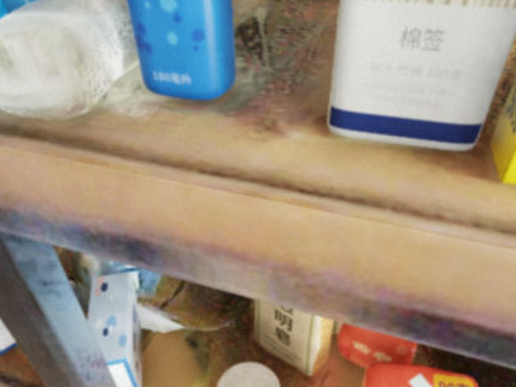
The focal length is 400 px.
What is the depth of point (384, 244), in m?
0.120
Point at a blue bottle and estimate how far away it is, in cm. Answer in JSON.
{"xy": [199, 61], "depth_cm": 17.3}
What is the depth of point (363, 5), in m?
0.129
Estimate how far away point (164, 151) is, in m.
0.152
